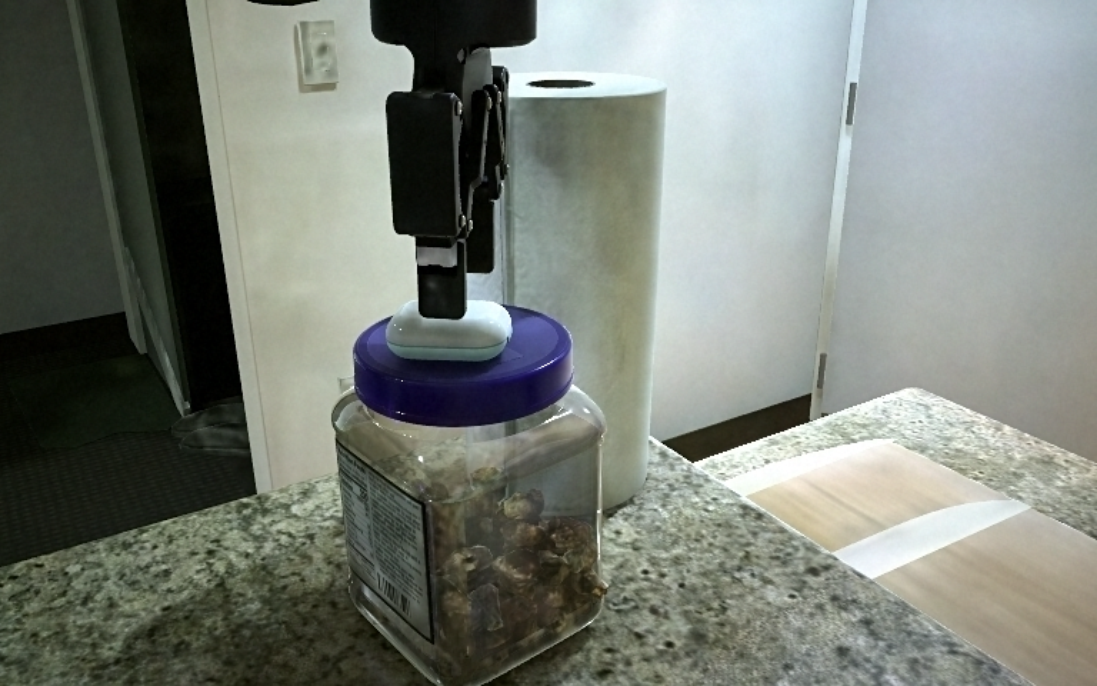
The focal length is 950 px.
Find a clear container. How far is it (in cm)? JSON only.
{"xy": [526, 499], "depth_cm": 47.7}
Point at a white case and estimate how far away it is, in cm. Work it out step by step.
Position in the image: (407, 335)
Endpoints: (385, 330), (512, 330)
Apparent span = 512 − 385 = 127 px
Actual span ≈ 6.3 cm
Distance from the camera = focal length × actual span ÷ apparent span = 950 × 6.3 ÷ 127 = 47.1 cm
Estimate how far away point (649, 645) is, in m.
0.534
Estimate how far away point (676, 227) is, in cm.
237.0
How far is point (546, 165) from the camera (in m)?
0.565
